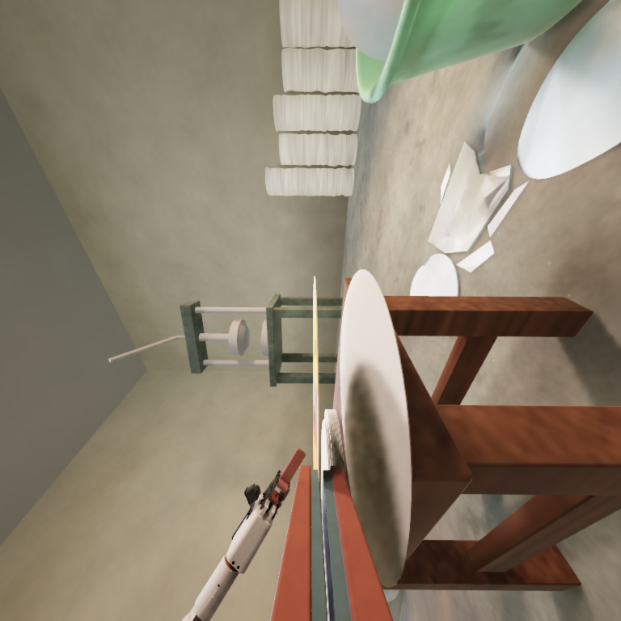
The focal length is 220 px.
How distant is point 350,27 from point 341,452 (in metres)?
0.595

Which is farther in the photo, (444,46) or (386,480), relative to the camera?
(444,46)

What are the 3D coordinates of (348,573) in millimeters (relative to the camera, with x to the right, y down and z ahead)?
(8, 57, 49)

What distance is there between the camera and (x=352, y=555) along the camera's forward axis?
52 millimetres

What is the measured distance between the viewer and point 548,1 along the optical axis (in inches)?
9.98

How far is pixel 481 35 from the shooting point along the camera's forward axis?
27.3 cm

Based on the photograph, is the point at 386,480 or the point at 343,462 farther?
the point at 343,462

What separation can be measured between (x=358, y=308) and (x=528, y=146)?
1.440 feet

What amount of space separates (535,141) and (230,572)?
0.890 metres

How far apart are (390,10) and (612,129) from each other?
0.309 meters

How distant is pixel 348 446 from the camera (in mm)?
220

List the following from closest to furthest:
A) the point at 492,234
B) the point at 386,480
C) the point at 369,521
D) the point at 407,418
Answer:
1. the point at 407,418
2. the point at 386,480
3. the point at 369,521
4. the point at 492,234

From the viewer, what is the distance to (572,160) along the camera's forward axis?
297 mm

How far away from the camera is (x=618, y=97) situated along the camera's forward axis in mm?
251

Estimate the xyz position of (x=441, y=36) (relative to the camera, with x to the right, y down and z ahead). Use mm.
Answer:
(150, -312, 255)

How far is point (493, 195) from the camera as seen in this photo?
420 millimetres

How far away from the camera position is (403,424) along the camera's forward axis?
0.092m
